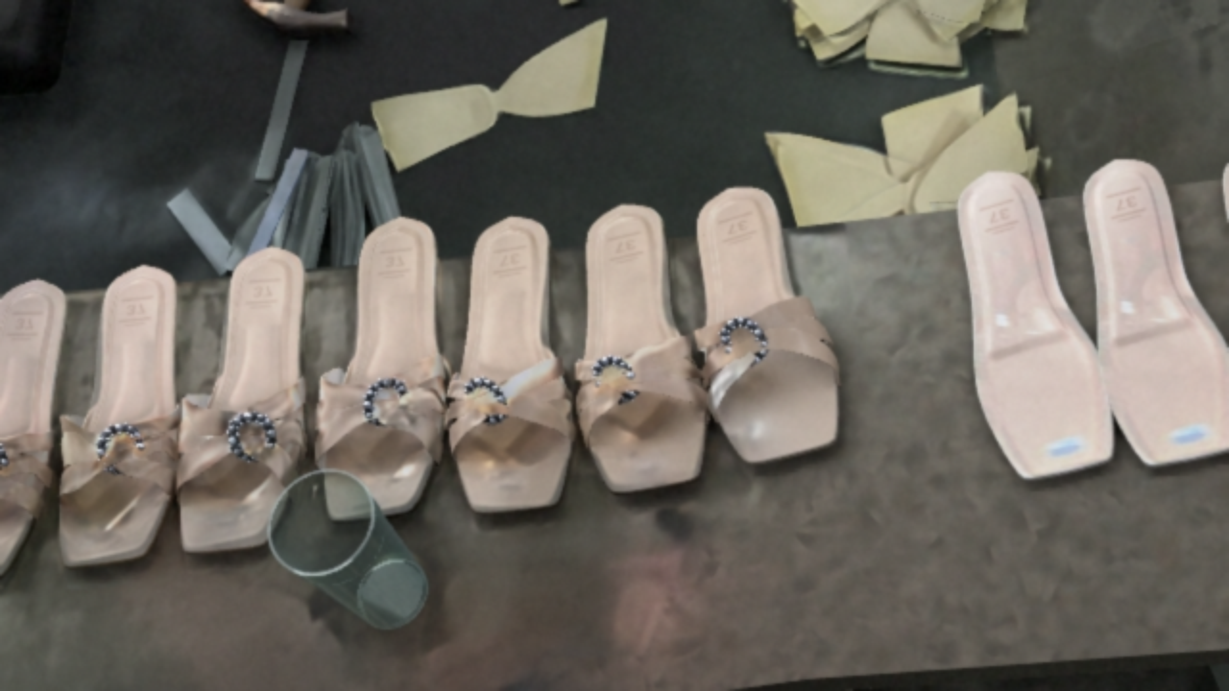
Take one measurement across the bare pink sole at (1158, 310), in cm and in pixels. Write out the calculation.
True size ≈ 7.3 cm
Endpoints: (1096, 317), (1201, 306)
Size in pixels = sqrt((1201 - 1096)^2 + (317 - 306)^2) = 106 px
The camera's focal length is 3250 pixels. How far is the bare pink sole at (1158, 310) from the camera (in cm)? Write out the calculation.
Depth = focal length * true size / size in pixels = 3250 * 7.3 / 106 = 223.8 cm
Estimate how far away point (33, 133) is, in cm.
289.3
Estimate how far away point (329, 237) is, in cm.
274.8
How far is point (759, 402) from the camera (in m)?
2.33
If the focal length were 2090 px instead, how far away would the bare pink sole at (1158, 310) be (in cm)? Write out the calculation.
Depth = focal length * true size / size in pixels = 2090 * 7.3 / 106 = 143.9 cm
